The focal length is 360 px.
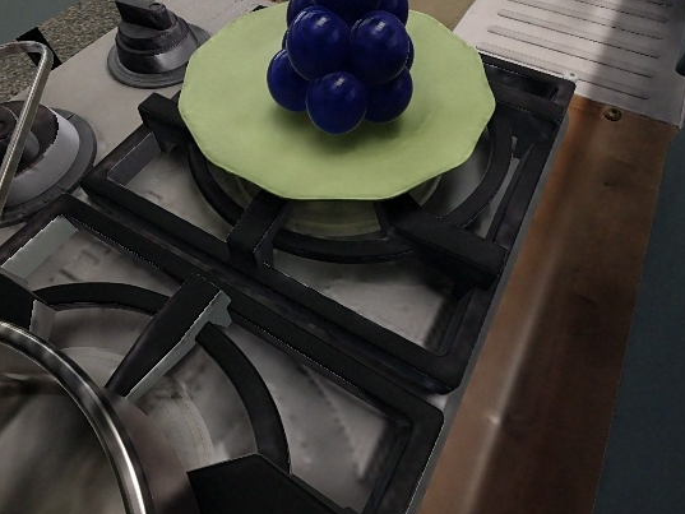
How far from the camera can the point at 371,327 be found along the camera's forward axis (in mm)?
96

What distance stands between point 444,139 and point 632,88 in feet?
0.453

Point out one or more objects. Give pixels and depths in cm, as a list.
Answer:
- blue fruit (329, 60): 9.3 cm
- knob (160, 37): 15.0 cm

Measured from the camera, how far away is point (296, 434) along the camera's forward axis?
0.301ft

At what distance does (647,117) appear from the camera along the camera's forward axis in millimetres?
172

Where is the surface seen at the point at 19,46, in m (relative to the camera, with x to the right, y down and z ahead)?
(-0.074, -0.048, 0.079)

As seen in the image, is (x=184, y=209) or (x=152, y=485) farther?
(x=184, y=209)

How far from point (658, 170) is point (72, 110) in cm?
24.7

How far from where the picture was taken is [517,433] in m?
0.106

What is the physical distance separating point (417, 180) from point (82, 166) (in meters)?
0.122

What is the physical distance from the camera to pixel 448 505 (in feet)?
0.316

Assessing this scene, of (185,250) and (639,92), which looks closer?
(185,250)

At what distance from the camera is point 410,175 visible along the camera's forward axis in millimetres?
99

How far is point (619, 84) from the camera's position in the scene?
18.1 cm

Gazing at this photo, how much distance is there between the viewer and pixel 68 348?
98mm

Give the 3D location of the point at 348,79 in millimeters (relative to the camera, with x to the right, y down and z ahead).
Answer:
(1, -47, 96)

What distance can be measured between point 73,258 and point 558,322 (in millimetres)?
162

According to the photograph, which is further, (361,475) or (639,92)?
(639,92)
